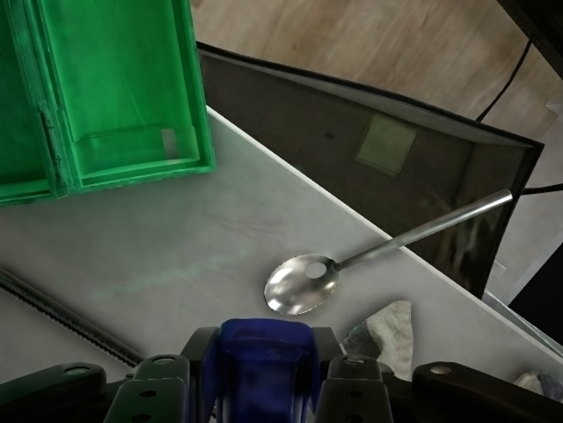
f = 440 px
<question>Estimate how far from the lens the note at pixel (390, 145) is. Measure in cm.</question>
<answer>Roughly 46 cm from the viewpoint.</answer>
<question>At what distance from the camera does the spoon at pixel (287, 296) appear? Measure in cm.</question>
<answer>It's about 28 cm away.</answer>
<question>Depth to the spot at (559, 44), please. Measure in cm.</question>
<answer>Looks like 67 cm.</answer>
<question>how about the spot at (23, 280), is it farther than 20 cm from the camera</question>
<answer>yes</answer>
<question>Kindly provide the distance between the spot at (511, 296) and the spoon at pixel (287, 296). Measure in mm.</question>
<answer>I'd say 386 mm.</answer>
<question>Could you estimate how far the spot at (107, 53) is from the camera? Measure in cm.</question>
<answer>It's about 25 cm away.</answer>
